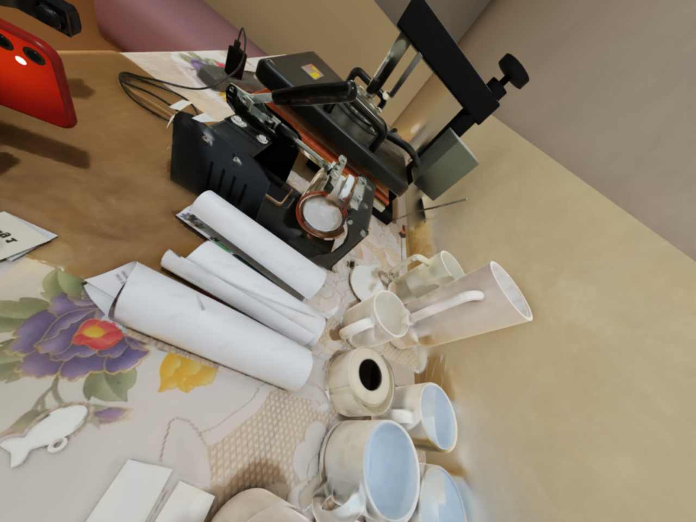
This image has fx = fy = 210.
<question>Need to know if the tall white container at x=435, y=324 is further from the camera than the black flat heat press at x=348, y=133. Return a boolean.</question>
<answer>false</answer>
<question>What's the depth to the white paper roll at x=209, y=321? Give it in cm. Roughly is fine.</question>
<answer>about 23 centimetres</answer>
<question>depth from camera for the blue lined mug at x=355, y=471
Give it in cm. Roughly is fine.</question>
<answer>about 22 centimetres</answer>
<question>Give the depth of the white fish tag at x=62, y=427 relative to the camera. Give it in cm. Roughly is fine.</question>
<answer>about 17 centimetres</answer>
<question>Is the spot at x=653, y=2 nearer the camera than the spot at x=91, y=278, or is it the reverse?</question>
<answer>the spot at x=91, y=278</answer>
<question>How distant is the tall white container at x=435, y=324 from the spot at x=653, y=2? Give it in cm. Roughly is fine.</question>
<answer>about 85 centimetres</answer>
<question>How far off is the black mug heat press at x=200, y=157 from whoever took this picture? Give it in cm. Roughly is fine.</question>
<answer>about 30 centimetres</answer>
